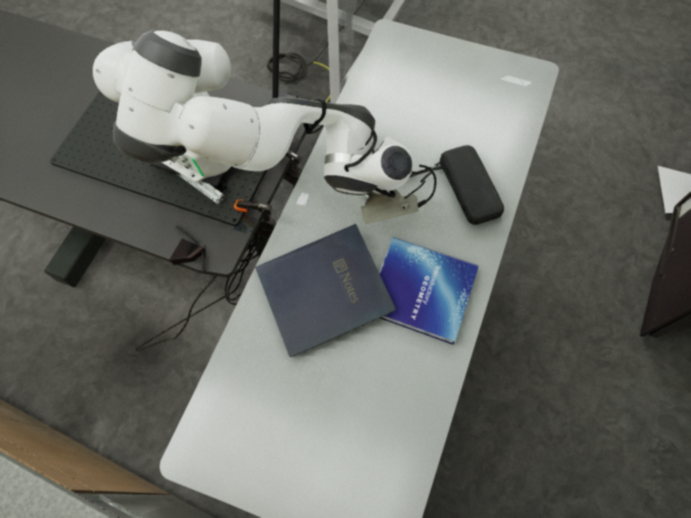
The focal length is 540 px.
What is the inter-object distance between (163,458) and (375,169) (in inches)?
31.79

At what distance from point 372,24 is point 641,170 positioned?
1390mm

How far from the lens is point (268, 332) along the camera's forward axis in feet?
4.390

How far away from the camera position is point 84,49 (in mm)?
1718

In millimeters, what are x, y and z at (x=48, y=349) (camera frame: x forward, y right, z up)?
(2081, -1156, -352)

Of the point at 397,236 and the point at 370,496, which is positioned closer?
the point at 370,496

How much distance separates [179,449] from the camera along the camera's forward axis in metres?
1.229

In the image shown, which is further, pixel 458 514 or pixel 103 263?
pixel 103 263

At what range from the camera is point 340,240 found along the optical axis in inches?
54.34

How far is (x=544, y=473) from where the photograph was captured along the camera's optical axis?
1.878m

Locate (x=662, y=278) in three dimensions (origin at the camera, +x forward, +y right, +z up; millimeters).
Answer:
(2074, 1228, -75)

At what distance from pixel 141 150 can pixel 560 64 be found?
2.358m

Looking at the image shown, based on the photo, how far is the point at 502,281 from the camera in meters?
2.169

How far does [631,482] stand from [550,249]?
0.905 meters

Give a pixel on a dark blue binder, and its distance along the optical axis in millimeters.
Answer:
(318, 307), 1326 millimeters

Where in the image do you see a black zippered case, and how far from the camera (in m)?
(471, 173), 1.466 m

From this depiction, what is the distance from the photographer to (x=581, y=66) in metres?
2.619

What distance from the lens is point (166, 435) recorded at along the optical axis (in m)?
1.946
